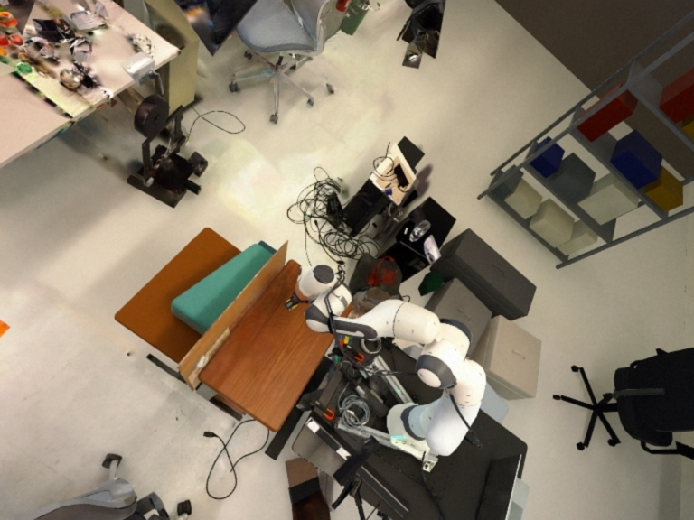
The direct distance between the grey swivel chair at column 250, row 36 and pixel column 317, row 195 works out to 113 cm.
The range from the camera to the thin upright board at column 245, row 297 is 140 cm.
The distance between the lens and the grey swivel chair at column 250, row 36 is 253 cm.
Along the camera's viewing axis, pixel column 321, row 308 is 120 cm out.
